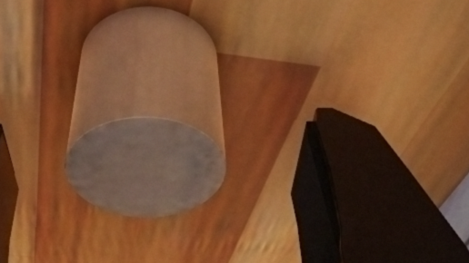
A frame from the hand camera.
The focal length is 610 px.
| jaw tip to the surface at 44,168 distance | 5.2 cm. |
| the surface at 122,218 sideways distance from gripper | Left by 1.1 cm. |
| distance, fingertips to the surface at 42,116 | 3.9 cm. |
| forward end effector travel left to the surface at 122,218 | 2.4 cm. |
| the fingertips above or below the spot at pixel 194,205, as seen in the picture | Above. |
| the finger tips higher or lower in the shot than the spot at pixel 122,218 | Higher. |
